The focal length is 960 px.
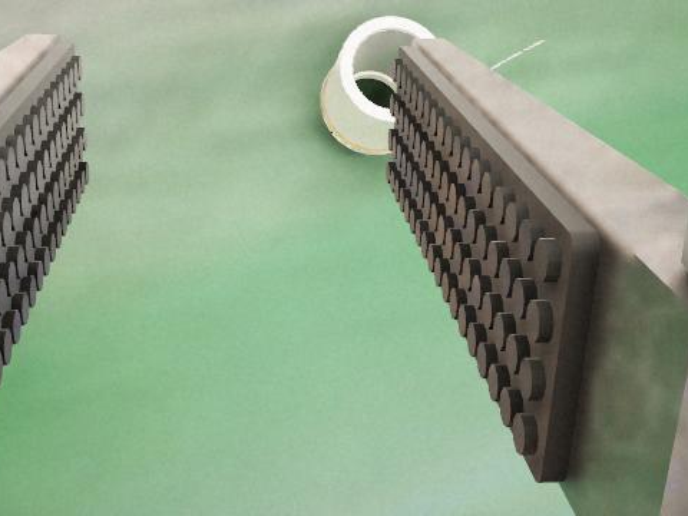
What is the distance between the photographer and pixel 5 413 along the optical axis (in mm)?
221

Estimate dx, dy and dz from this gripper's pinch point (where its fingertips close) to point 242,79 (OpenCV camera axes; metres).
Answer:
(-0.011, -0.025, 0.109)

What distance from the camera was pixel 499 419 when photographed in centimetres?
24.0

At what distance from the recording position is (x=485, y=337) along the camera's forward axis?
0.087 metres

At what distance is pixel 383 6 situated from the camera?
25.1 centimetres

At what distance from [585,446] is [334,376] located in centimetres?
16.8

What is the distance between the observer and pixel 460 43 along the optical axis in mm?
253

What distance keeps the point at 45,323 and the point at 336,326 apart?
0.070 m

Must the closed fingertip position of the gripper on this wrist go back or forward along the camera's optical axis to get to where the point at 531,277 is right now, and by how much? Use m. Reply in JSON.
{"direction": "back", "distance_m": 0.059}

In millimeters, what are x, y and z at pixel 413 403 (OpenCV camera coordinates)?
(17, 36, 237)

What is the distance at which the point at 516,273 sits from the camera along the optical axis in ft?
0.251

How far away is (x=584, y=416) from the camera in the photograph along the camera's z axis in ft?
0.226

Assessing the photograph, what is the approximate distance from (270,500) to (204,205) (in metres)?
0.073

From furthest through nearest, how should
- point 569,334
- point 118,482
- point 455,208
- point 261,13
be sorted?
point 261,13, point 118,482, point 455,208, point 569,334

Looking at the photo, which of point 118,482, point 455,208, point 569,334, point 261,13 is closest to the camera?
point 569,334

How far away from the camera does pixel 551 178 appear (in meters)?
0.076

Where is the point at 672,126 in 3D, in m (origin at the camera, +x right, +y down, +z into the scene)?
(0.087, -0.035, 0.259)

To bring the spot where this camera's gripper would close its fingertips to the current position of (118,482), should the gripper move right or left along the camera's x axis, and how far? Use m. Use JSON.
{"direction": "left", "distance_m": 0.038}

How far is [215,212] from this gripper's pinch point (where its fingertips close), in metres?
0.105

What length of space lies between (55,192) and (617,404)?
6.8cm

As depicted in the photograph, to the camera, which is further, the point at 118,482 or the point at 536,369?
the point at 118,482

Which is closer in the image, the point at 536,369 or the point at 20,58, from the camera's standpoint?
the point at 536,369

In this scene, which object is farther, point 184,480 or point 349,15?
point 349,15

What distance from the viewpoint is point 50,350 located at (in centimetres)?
22.5

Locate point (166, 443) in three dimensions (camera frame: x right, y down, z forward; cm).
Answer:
(-4.2, 4.4, 22.6)

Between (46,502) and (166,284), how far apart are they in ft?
0.189
